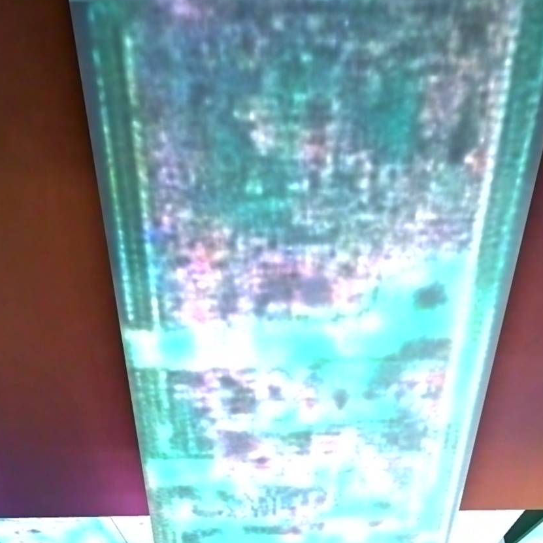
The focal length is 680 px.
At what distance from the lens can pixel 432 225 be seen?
0.10m

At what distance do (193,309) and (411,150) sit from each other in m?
0.04

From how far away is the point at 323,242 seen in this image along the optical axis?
101 mm

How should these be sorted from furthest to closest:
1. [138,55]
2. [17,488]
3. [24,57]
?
[17,488] > [24,57] > [138,55]

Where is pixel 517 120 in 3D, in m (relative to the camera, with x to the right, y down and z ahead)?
(0.033, -0.020, 0.091)

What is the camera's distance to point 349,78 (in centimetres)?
8.7

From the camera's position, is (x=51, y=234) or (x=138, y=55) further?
(x=51, y=234)

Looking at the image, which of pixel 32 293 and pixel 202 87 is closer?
pixel 202 87

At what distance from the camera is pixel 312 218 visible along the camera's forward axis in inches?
3.87

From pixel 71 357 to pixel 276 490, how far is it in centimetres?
5.0

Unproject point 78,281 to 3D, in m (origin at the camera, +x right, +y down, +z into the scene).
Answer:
(-0.037, 0.002, 0.130)

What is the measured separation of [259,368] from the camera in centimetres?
11.4

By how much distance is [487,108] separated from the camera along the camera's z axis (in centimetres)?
9.0

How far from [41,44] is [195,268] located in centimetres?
4.2

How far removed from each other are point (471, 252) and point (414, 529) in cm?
6.7

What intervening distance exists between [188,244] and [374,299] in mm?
30

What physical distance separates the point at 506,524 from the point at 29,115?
0.22 m

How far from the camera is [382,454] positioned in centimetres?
12.7

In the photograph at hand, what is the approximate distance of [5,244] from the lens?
12.5 centimetres

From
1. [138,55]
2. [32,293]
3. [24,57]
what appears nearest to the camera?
[138,55]

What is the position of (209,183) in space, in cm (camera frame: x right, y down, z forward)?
(-0.9, -1.2, 9.5)

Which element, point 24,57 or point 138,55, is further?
point 24,57

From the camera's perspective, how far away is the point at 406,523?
0.454 feet
